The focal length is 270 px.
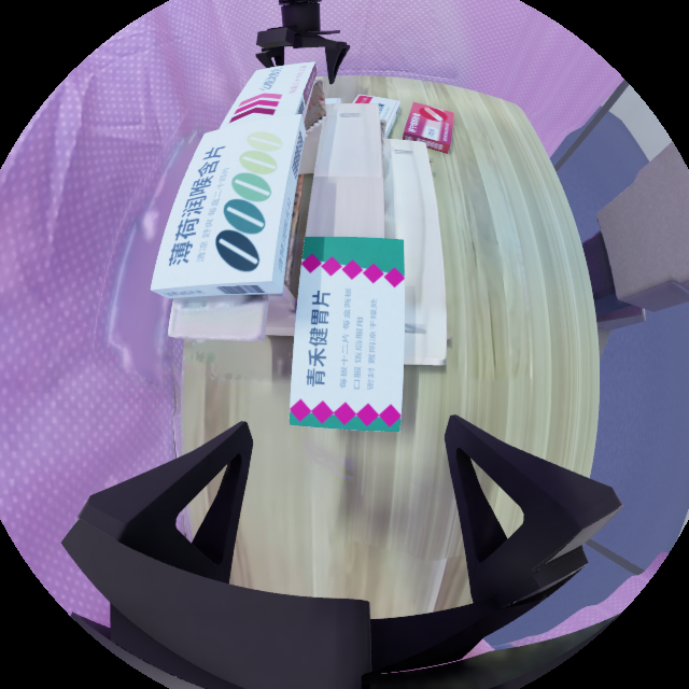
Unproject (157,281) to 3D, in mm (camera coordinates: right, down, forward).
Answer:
(-106, -36, 123)

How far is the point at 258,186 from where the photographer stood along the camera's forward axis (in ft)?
0.415

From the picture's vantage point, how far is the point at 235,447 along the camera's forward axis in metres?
0.093

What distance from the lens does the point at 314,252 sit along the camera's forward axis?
0.600ft

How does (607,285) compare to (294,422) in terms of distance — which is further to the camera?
(607,285)

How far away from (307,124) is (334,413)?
31.4 centimetres

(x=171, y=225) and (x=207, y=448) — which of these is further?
(x=171, y=225)

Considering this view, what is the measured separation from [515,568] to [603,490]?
3.3 centimetres

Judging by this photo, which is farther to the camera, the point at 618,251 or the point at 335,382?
the point at 618,251

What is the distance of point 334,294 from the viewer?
17.8 cm

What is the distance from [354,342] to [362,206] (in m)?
0.123

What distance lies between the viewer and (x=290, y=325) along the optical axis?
0.773 feet

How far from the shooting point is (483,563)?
0.060 m

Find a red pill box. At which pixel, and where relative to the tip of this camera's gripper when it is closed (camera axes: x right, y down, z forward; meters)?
[430, 118], offset (0.141, -0.413, 0.205)

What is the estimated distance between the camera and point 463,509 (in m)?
0.083

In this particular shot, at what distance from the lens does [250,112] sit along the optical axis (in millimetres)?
144

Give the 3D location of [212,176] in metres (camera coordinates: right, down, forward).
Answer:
(-0.083, -0.107, 0.131)

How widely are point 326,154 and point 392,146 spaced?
128mm
